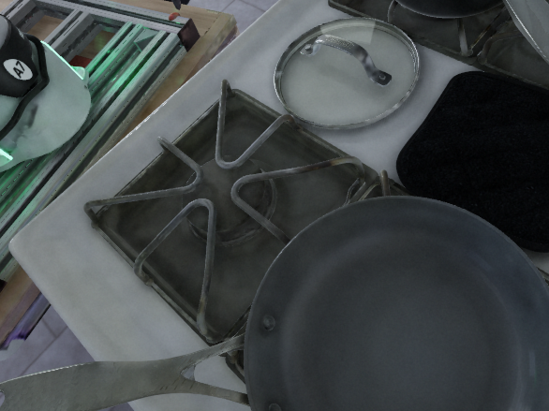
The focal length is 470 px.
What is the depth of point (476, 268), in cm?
35.4
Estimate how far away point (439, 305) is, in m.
0.351
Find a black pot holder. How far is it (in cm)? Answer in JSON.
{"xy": [465, 153], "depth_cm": 44.8}
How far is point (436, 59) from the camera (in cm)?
53.6
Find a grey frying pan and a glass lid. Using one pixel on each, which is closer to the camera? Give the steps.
Grey frying pan: at (421, 380), depth ≈ 32.7 cm
Glass lid: at (319, 93), depth ≈ 51.7 cm
Depths: 32.7 < 51.7
Answer: grey frying pan
